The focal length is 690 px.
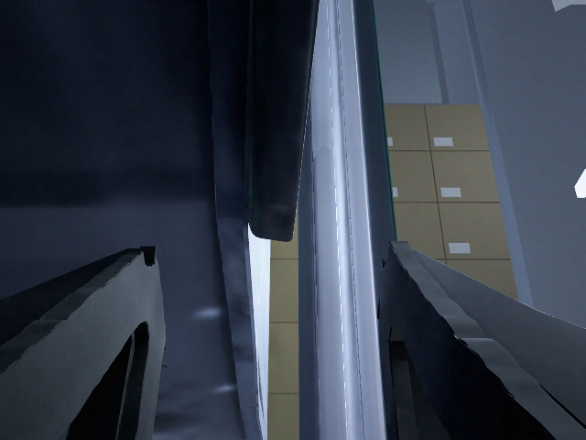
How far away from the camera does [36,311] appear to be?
64 mm

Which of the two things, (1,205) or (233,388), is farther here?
(233,388)

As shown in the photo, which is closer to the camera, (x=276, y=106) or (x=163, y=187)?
(x=276, y=106)

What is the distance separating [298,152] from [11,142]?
0.147ft

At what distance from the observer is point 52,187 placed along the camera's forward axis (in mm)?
114

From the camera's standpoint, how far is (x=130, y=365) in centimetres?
9.1

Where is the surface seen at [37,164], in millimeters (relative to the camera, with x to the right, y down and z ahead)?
(-40, -9, 109)

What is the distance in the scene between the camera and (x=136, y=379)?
0.297 feet

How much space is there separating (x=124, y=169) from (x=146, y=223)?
16 millimetres

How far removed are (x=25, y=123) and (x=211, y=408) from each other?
0.133 m

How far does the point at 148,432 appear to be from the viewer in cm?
9.3

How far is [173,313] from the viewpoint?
6.09 inches

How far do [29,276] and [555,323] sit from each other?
110 mm

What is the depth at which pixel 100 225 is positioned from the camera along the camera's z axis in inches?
4.87

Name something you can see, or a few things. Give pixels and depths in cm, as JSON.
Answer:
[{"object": "grey case side panel", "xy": [260, 64], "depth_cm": 7.9}]

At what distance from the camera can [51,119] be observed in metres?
0.100

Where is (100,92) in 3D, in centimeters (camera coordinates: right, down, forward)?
(-2.7, -1.8, 9.5)
